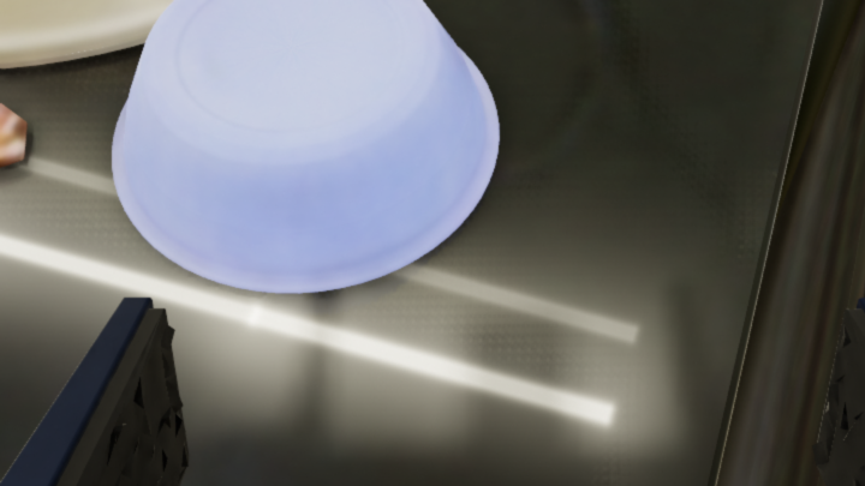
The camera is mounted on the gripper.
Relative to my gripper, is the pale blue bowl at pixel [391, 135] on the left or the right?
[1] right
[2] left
[2] left
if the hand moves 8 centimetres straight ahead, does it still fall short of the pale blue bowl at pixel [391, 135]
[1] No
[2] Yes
[2] Yes
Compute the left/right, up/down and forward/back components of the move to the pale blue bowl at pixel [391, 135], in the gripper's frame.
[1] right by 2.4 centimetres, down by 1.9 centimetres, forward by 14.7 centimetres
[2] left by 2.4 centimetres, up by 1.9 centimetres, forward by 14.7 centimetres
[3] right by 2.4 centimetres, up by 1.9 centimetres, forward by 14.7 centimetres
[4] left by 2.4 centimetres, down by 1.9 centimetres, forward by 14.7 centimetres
[4] left by 2.4 centimetres, down by 1.9 centimetres, forward by 14.7 centimetres
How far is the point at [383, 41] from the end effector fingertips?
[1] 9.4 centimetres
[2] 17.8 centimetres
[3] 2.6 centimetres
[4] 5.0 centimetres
[2] 17.8 centimetres
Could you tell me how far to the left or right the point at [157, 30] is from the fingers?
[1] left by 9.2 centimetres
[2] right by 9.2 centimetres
[1] left by 9.2 centimetres
